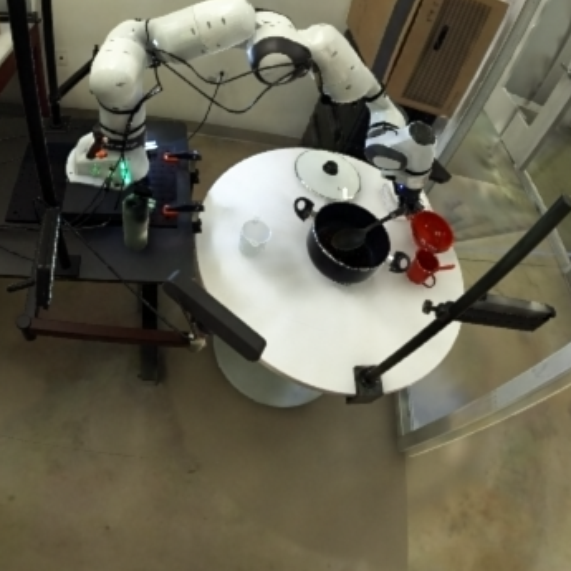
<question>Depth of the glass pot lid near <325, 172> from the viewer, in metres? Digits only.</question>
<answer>1.446</answer>
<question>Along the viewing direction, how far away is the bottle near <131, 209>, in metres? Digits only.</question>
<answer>0.872</answer>
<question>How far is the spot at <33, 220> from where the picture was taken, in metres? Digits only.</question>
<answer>0.941</answer>
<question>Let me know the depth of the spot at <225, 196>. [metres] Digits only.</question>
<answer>1.311</answer>
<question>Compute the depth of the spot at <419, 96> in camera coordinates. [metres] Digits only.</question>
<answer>1.495</answer>
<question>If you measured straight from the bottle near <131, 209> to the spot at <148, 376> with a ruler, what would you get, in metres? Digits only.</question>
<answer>0.938</answer>
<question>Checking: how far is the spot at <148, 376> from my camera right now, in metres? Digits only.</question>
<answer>1.619</answer>
